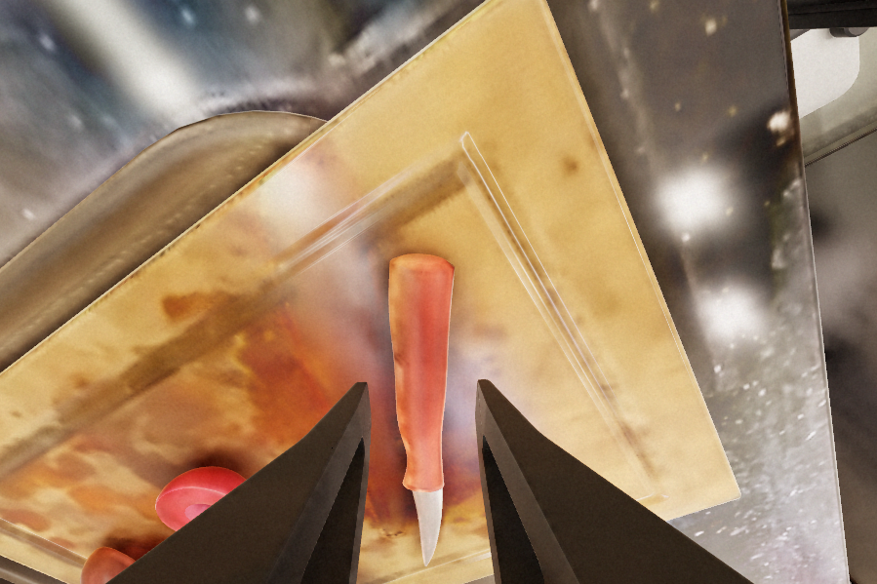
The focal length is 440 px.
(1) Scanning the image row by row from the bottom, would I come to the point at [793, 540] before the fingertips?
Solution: Yes.
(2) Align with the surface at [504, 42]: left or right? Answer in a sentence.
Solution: In this image, the surface at [504, 42] sits on the gripper's right.
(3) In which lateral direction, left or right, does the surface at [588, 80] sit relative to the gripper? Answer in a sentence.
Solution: To center on the surface at [588, 80], the arm must translate right.
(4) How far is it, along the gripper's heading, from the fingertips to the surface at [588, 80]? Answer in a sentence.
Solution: In the gripper's forward direction, the gap from the tips to the surface at [588, 80] measures 5.5 cm.
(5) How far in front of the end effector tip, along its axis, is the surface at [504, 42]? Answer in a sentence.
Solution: Depth-wise, along the approach, the surface at [504, 42] lies in front of the fingers by 1.2 cm.
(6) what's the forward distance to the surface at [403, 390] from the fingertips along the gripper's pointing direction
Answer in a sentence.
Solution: Only counting the approach direction, the surface at [403, 390] is forward of the fingertip plane by 0.7 cm.
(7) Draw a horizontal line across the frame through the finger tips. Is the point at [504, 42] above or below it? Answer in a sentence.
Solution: In the frame, the point at [504, 42] is above the finger tips.
